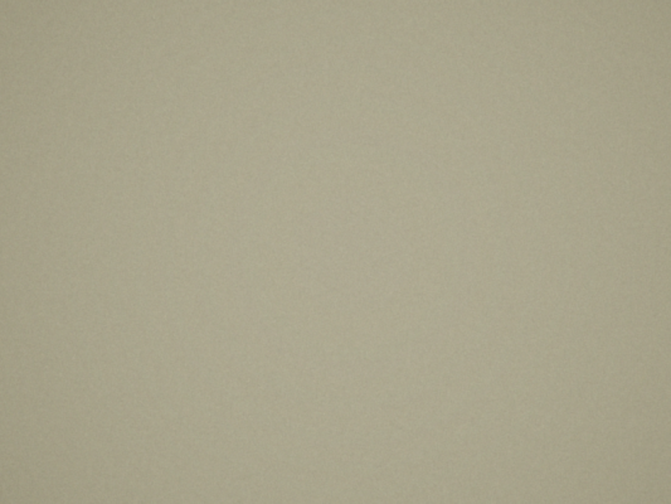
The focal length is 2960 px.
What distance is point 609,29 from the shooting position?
1.341 ft

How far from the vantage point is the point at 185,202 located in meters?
0.459

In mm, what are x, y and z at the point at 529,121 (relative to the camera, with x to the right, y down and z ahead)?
(28, -19, 424)

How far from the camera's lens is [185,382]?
19.04 inches

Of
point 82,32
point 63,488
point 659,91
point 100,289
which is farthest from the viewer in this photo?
point 63,488

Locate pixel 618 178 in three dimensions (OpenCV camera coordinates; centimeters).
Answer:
(4.1, -1.1, 42.4)

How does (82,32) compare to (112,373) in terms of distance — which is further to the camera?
(112,373)

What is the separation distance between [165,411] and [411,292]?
5.8 centimetres

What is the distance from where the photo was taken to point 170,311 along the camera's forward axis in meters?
0.475

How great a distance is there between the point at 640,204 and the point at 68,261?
10.1 centimetres

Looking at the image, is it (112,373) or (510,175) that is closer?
(510,175)

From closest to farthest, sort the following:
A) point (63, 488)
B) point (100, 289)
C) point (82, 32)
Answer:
point (82, 32) → point (100, 289) → point (63, 488)

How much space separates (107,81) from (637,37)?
3.41 inches

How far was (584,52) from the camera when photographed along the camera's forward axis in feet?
1.354

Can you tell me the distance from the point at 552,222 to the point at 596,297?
1.4 cm

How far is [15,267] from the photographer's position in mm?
482

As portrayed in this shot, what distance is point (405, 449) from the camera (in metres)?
0.474

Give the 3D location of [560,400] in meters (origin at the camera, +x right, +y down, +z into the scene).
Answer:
(0.035, 0.023, 0.455)

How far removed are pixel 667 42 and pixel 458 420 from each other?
0.280 ft

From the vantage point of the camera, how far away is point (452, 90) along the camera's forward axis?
42.6cm

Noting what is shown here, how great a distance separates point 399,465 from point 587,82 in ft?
0.289

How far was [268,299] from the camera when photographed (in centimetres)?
46.5

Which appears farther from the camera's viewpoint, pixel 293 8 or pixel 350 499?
pixel 350 499
